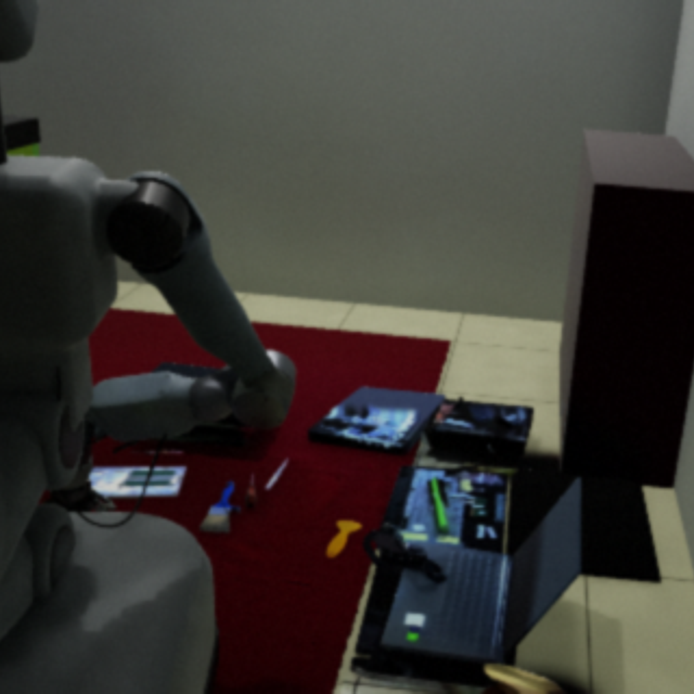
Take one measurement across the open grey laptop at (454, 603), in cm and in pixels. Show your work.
Actual span ≈ 36.7 cm
Opposite edges: (384, 630), (580, 555)
Span in pixels = √((580 − 384)² + (630 − 555)²) = 210 px
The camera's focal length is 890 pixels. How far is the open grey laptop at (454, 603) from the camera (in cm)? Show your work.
Depth = focal length × actual span / span in pixels = 890 × 36.7 / 210 = 155.5 cm
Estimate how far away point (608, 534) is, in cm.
189.7
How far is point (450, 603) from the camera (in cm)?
159.8
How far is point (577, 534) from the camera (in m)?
1.491
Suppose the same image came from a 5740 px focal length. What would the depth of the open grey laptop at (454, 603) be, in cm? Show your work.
Depth = focal length × actual span / span in pixels = 5740 × 36.7 / 210 = 1003.1 cm
